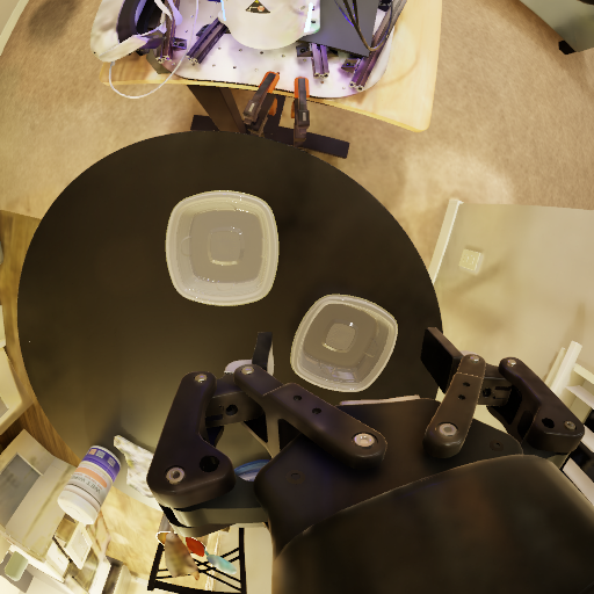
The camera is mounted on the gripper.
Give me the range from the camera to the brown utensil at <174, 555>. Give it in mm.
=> Around 427 millimeters.
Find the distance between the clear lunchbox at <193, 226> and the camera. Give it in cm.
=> Maybe 46.5 centimeters.
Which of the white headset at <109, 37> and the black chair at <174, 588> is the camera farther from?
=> The black chair is the more distant one.
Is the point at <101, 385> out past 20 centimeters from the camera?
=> Yes.
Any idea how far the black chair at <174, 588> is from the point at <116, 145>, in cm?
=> roughly 204.5 centimeters
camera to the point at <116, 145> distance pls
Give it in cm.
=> 105.8 centimeters.
